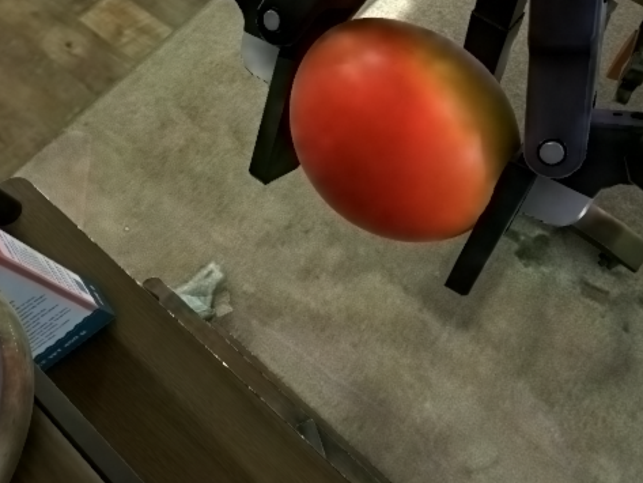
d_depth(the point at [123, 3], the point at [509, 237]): 0.42 meters
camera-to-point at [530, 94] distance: 0.10 meters
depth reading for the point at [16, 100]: 1.51 meters
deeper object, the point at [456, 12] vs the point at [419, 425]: The point at [456, 12]
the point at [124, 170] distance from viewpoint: 1.37 meters
